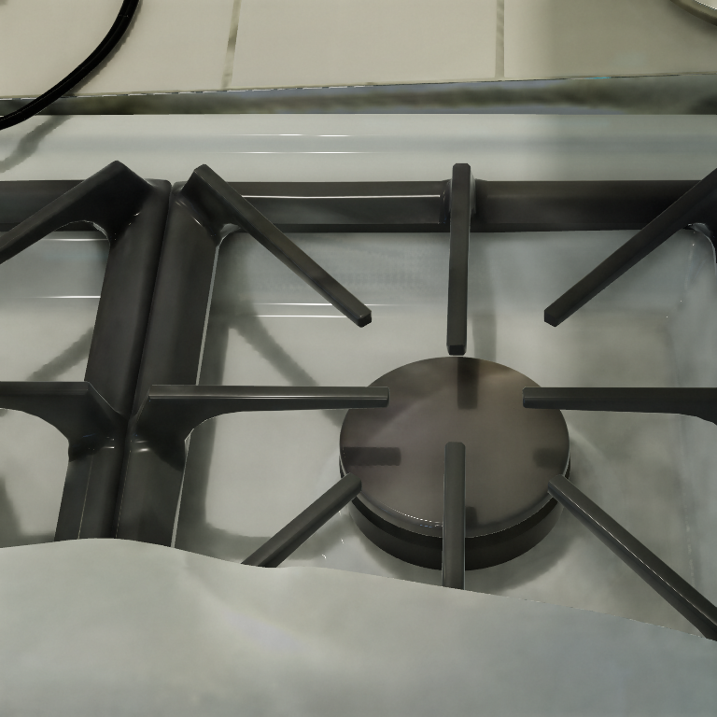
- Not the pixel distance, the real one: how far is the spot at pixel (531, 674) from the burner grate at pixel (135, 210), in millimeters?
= 274
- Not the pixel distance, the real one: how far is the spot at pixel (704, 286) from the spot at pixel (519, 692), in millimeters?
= 227
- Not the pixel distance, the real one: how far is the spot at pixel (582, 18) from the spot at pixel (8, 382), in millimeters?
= 294
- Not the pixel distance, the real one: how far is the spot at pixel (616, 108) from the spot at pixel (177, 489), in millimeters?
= 255
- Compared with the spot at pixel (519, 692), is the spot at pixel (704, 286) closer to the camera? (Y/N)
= N
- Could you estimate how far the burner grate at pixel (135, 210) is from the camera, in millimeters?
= 765
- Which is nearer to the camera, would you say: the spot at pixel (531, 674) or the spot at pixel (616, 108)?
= spot at pixel (531, 674)
